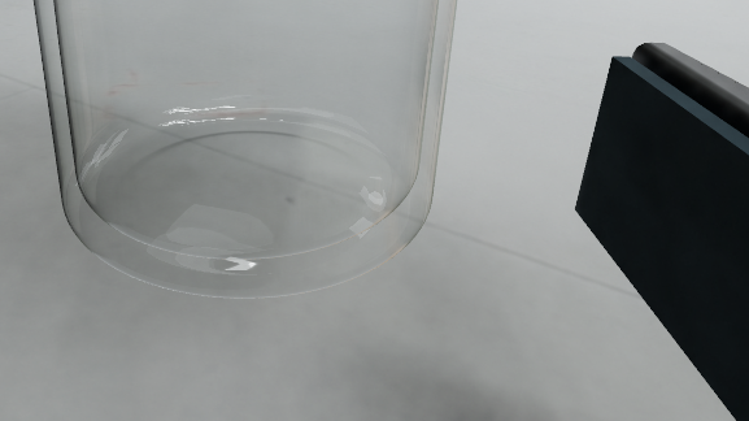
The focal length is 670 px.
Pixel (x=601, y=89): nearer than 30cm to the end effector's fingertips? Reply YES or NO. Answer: YES
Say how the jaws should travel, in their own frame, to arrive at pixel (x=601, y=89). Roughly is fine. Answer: 10cm to the right, 4cm down, 11cm forward
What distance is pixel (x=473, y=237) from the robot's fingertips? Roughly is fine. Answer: 7cm
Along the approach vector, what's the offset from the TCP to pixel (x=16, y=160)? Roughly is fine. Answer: 6cm
